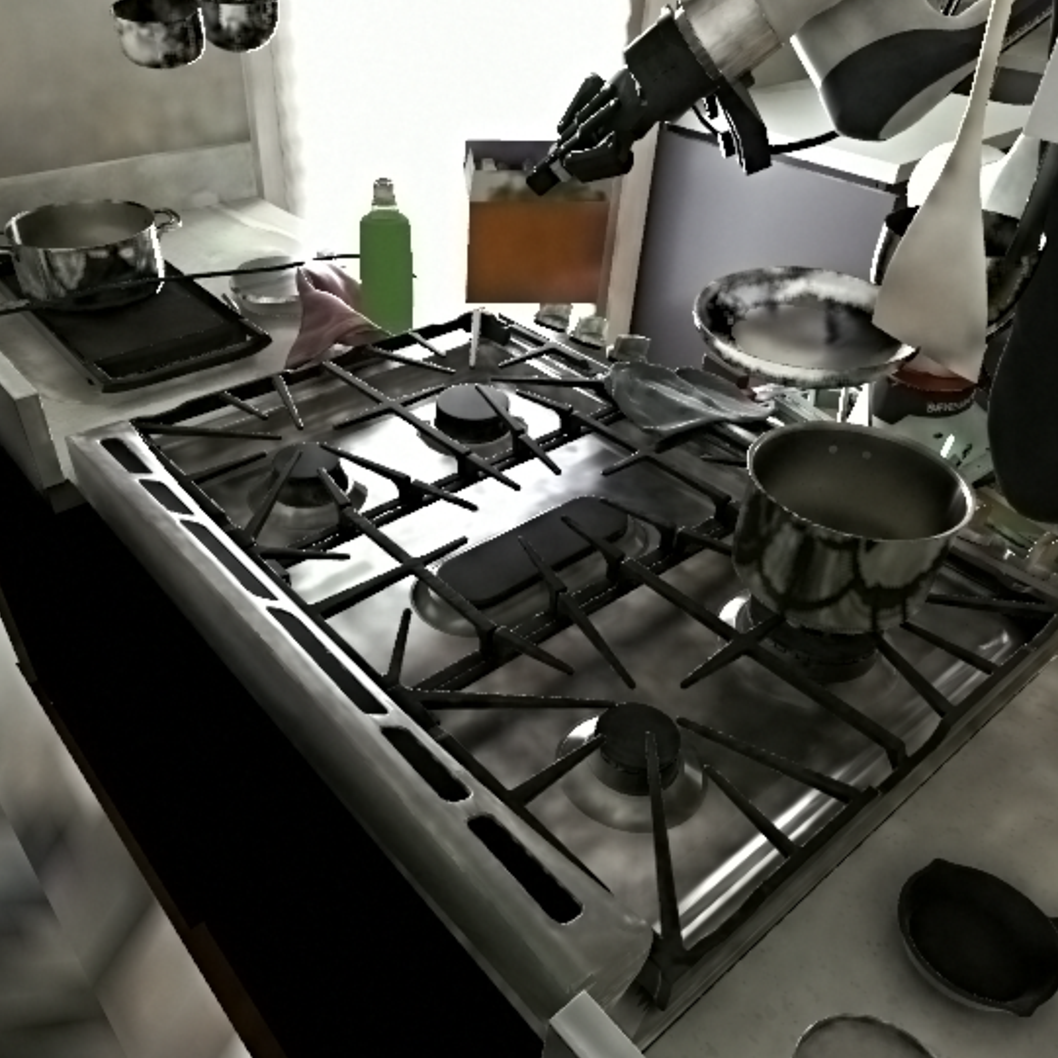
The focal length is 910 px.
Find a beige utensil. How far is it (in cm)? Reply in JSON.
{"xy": [931, 296], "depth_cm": 28.1}
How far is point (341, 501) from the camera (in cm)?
85.4
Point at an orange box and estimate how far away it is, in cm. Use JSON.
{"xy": [536, 245], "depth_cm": 88.1}
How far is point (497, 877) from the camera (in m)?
0.525
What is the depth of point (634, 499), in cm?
99.6
